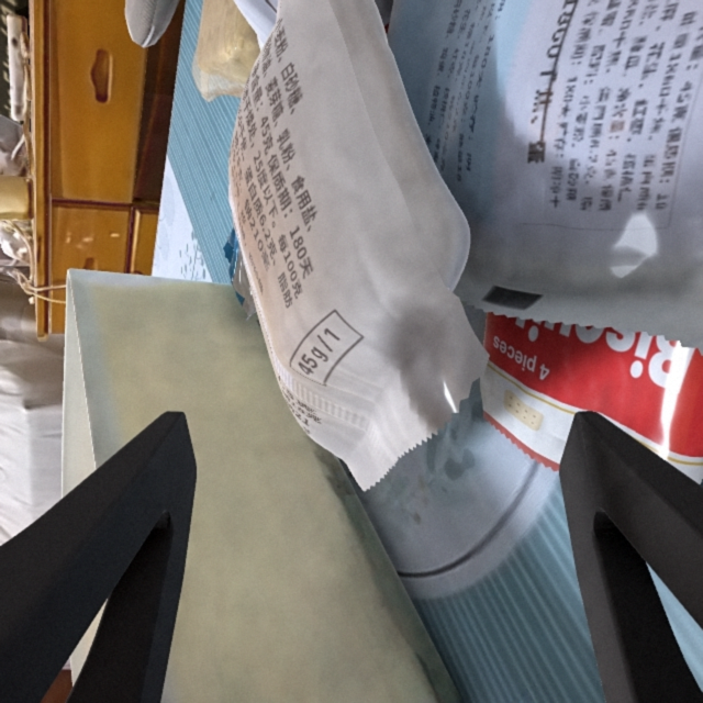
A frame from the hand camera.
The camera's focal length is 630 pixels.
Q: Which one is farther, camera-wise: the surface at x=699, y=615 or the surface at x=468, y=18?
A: The surface at x=468, y=18.
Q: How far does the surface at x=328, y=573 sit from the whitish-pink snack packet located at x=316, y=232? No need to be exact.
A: Roughly 13 cm.
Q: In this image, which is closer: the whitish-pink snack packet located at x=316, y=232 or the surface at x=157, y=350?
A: The whitish-pink snack packet located at x=316, y=232.
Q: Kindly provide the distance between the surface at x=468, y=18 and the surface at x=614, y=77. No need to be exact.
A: Roughly 5 cm.
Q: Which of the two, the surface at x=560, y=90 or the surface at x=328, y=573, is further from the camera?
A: The surface at x=328, y=573.
